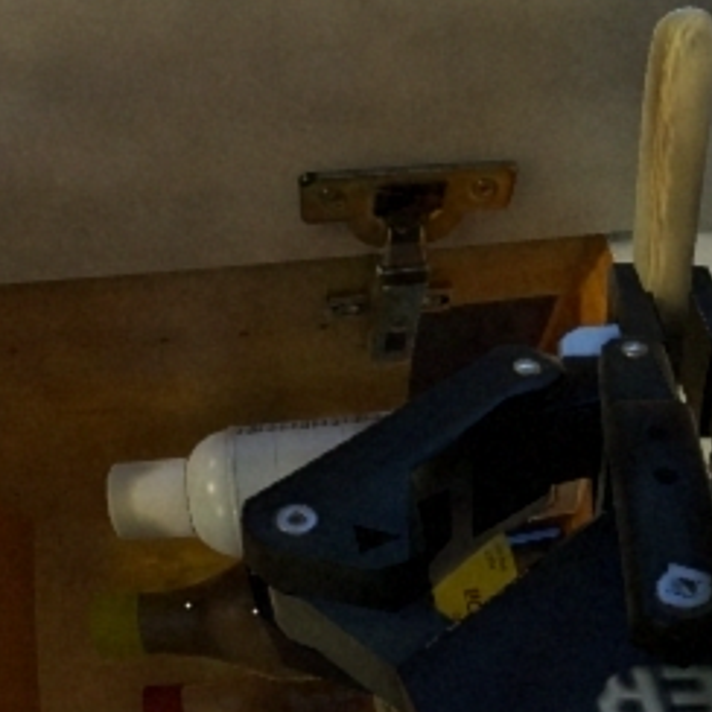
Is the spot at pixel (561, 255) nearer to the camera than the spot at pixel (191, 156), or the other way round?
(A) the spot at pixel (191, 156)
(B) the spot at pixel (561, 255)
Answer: A
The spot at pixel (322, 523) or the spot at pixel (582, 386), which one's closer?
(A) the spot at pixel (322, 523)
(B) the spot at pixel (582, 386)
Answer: A
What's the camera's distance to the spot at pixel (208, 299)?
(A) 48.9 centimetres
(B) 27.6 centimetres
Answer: B
